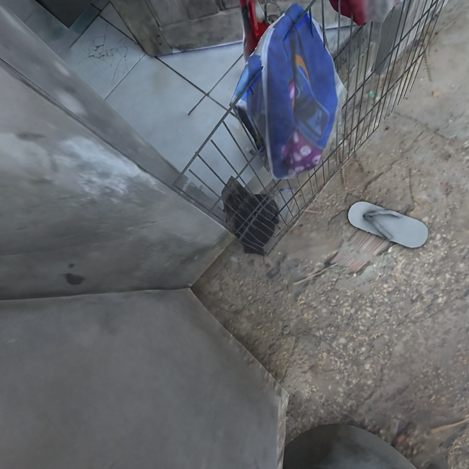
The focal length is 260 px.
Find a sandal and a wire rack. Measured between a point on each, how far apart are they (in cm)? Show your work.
Sandal: pixel (413, 232), depth ≈ 83.2 cm
Wire rack: pixel (339, 6), depth ≈ 41.2 cm
Gap across the image ≈ 53.2 cm
Depth gap = 83.2 - 41.2 = 42.0 cm
Straight-line distance = √(gap across the image² + depth gap²) = √(53.2² + 42.0²) = 67.8 cm
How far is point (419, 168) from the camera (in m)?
0.879
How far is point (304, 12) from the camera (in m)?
0.368
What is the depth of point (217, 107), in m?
0.913
